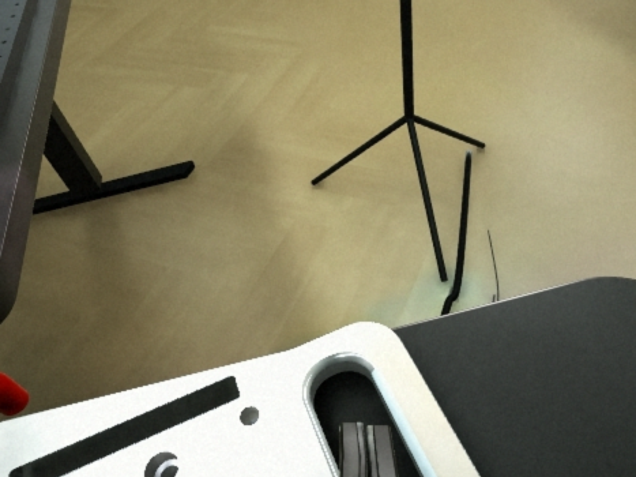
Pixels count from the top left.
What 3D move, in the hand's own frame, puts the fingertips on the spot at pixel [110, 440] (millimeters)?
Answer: It's 104 millimetres left, 27 millimetres down and 54 millimetres forward.
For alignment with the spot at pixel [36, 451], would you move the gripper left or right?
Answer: Left.
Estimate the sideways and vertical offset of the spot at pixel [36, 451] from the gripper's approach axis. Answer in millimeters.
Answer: The sideways and vertical offset from the gripper's axis to the spot at pixel [36, 451] is 136 millimetres left and 33 millimetres down.
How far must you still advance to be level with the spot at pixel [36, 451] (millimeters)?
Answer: It's 54 millimetres.
